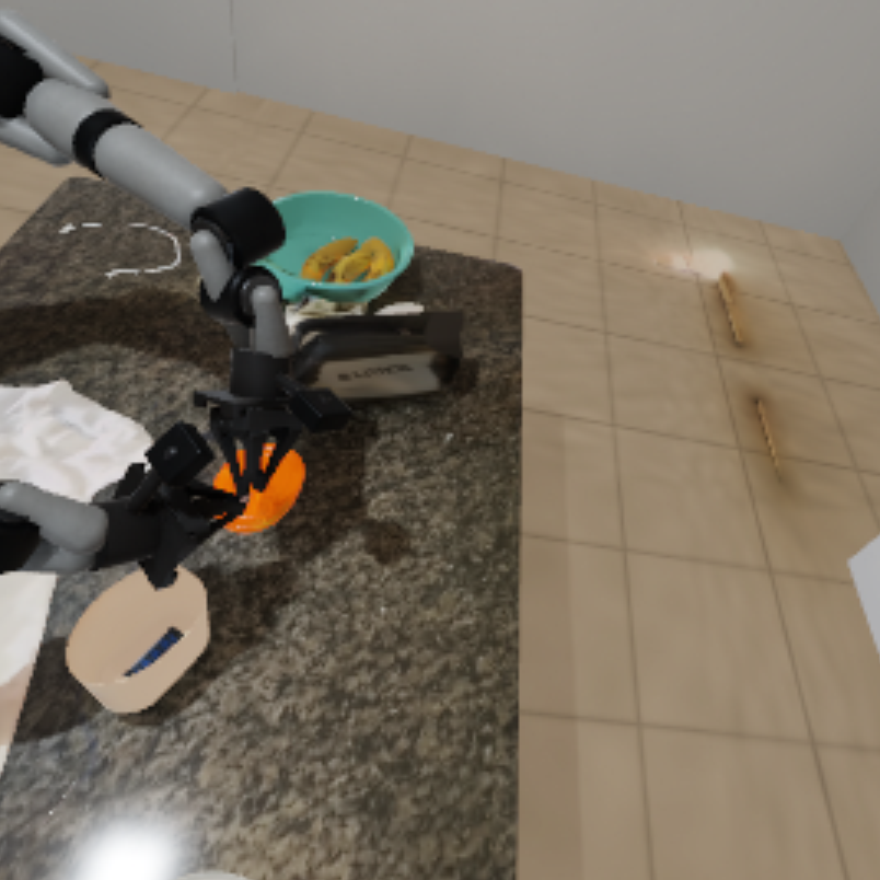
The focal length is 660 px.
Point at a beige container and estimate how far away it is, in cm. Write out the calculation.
Position in the image: (126, 615)
Opposite edges: (103, 594), (182, 673)
Size in pixels = sqrt((182 - 103)**2 + (673 - 594)**2) = 112 px
Actual size ~ 11.0 cm
Distance from the camera = focal length * actual size / size in pixels = 660 * 11.0 / 112 = 64.8 cm
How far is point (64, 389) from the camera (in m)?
0.862
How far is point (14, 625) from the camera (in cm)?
67.4
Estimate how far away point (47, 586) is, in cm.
70.6
